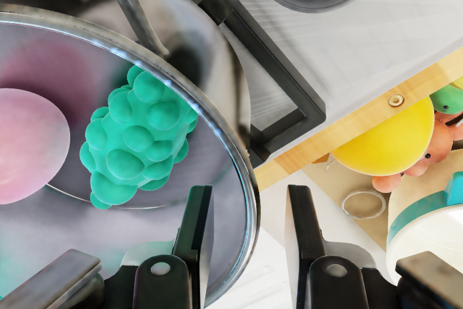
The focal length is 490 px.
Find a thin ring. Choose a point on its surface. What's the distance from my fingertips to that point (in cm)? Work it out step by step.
Where the fingertips would meet: at (248, 206), depth ≈ 15.5 cm
Thin ring: at (361, 191), depth ≈ 38.2 cm
Ahead = object depth - fingertip depth = 38.2 - 15.5 = 22.7 cm
Right of the fingertips ≈ 9.7 cm
Down from the fingertips ≈ 2.3 cm
Straight-line distance = √(ahead² + right² + down²) = √(22.7² + 9.7² + 2.3²) = 24.8 cm
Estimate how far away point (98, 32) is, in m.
0.112
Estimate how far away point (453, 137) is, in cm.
32.0
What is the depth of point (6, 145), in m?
0.161
